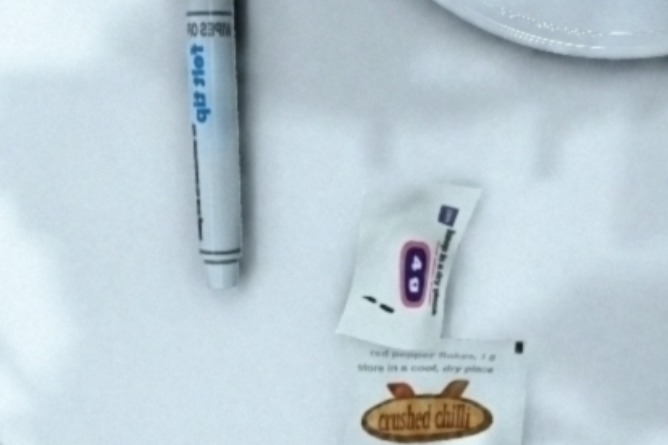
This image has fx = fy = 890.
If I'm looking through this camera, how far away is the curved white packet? 10.9 inches
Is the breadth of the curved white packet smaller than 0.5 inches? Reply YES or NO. NO
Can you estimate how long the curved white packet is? 2.1 inches
